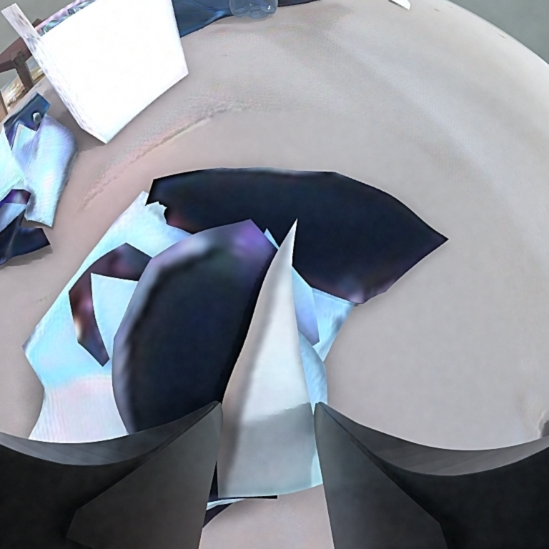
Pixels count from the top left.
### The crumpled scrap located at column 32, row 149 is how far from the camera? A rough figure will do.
approximately 18 cm

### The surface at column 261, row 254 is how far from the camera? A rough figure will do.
approximately 14 cm

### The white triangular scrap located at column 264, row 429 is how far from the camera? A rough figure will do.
approximately 11 cm

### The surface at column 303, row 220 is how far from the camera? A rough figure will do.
approximately 17 cm

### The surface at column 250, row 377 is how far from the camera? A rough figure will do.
approximately 11 cm

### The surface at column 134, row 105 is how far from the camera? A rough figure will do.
approximately 20 cm

